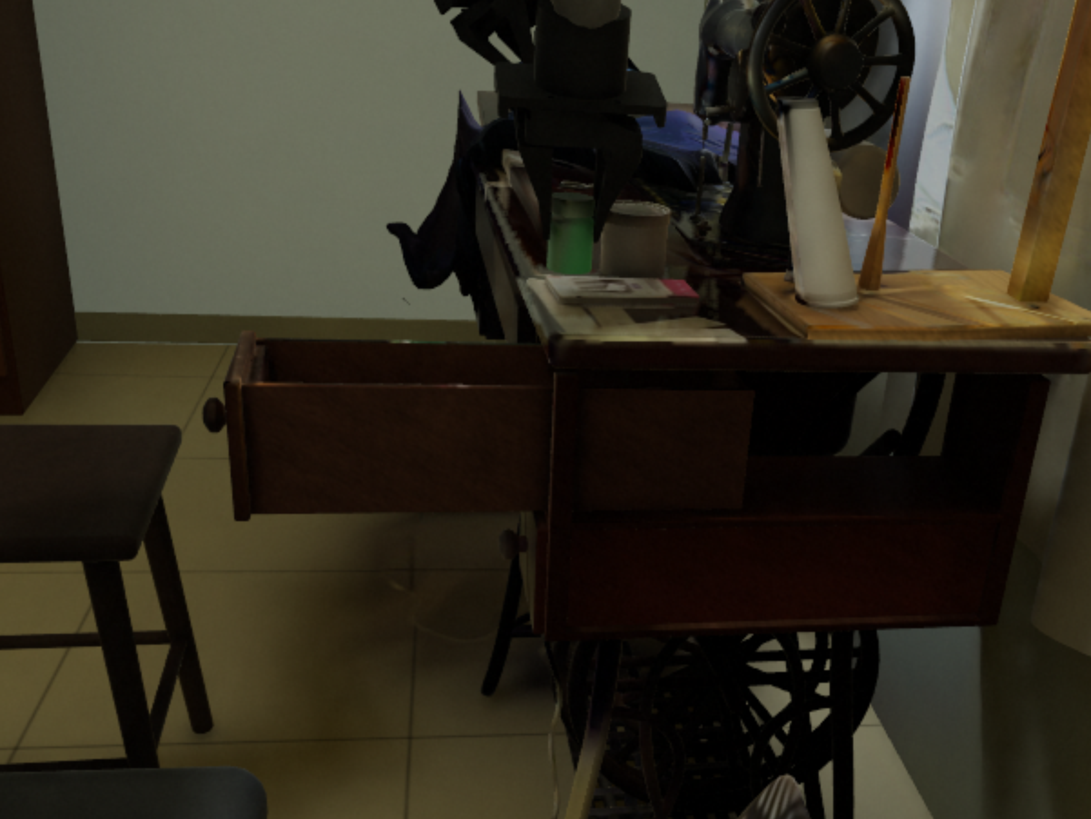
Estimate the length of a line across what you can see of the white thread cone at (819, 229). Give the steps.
Physical span ≈ 14.1 cm
Edges: (805, 98), (828, 308)
Span in the image = √((828 - 805)² + (308 - 98)²) = 211 px
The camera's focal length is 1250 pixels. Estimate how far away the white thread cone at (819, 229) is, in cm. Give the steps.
Depth = focal length × physical span / span in the image = 1250 × 14.1 / 211 = 83.5 cm
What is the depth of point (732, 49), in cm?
116.3
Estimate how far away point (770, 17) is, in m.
0.953
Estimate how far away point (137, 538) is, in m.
1.223
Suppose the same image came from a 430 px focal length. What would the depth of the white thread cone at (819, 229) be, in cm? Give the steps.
Depth = focal length × physical span / span in the image = 430 × 14.1 / 211 = 28.7 cm
